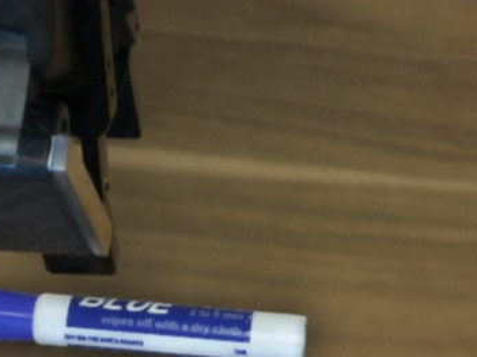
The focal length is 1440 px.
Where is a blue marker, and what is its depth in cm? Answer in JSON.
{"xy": [136, 325], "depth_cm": 48.5}
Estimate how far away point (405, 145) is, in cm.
55.3
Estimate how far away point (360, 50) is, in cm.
58.6
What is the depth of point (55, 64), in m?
0.351
